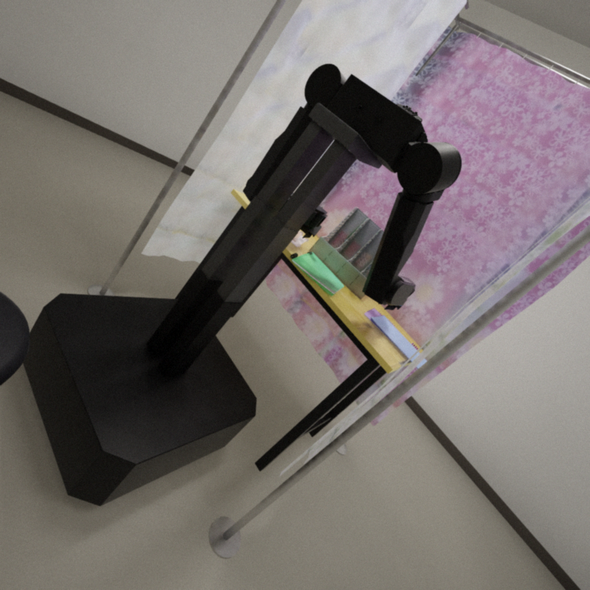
**How much extra distance from the camera does the light blue spiral binder at pixel (400, 341) have compared with the point at (418, 185) in millimetres?**
It's 547 millimeters deeper.

**How much extra distance from the camera does the point at (198, 389) have compared with the point at (23, 358) in millimetres?**
It's 501 millimeters deeper.

**How much extra distance from the camera does the green spiral binder at pixel (309, 259) have compared with the point at (293, 128) in millimetres?**
It's 369 millimeters deeper.

**Straight-line distance, the point at (98, 342) to the green spiral binder at pixel (309, 259) in millimetres?**
Approximately 806 millimeters.

